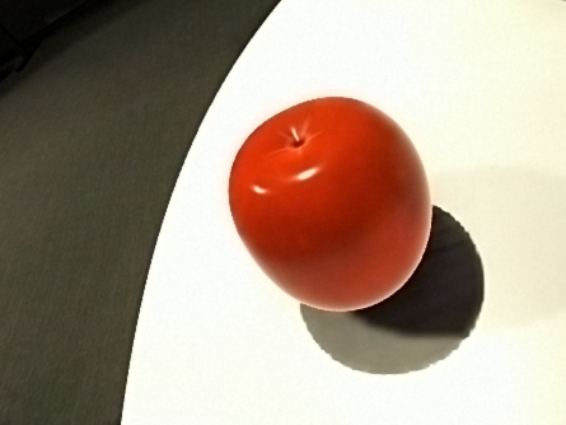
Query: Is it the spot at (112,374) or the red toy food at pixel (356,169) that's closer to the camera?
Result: The red toy food at pixel (356,169).
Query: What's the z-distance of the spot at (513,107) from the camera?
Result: 21.0 cm.
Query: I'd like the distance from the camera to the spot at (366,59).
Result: 28.9 cm.
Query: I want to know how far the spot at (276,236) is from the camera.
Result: 14.7 cm.
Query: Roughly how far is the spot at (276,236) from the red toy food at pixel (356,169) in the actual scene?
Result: 3.3 cm.
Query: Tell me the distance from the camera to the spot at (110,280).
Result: 154.2 cm.
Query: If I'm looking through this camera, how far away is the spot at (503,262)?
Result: 17.3 cm.
